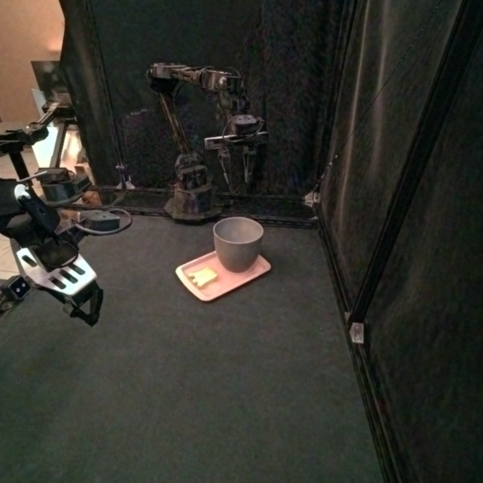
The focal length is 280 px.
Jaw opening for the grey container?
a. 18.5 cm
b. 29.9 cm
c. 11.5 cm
c. 11.5 cm
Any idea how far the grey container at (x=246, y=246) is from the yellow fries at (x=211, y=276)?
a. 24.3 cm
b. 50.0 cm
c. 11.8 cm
c. 11.8 cm
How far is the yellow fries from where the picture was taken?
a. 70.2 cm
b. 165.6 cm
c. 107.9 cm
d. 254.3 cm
a. 70.2 cm
